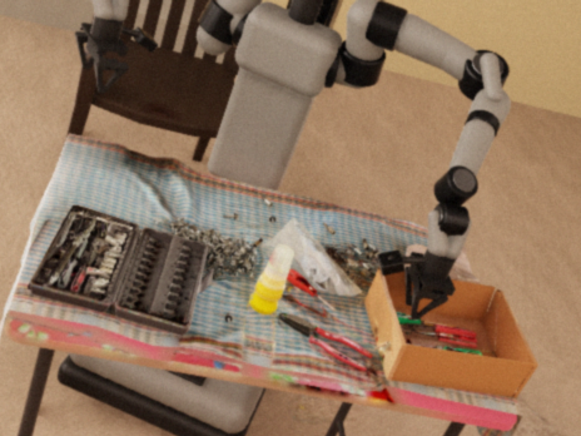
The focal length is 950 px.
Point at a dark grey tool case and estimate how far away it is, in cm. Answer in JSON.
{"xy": [170, 292], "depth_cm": 162.8}
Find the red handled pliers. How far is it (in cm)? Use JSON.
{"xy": [306, 330], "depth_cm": 170.5}
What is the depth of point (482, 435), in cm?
187.2
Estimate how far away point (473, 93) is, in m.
1.87
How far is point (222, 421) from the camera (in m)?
2.29
